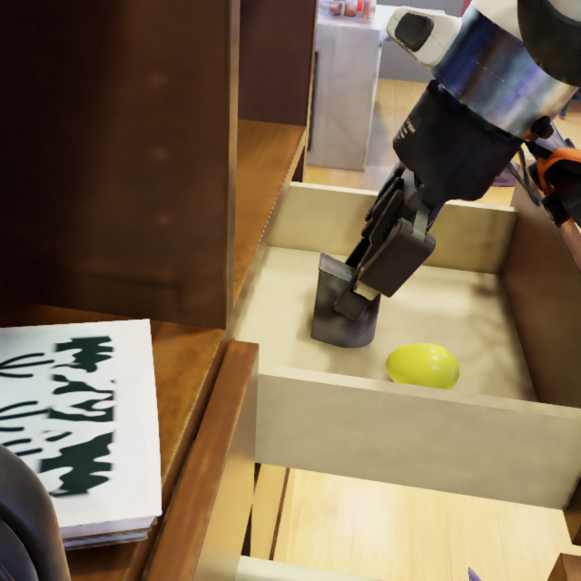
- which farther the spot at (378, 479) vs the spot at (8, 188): The spot at (378, 479).
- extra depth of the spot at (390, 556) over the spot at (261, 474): 102.3cm.
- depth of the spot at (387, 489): 162.7cm.
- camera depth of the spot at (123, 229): 29.7cm.
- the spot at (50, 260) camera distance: 31.3cm.
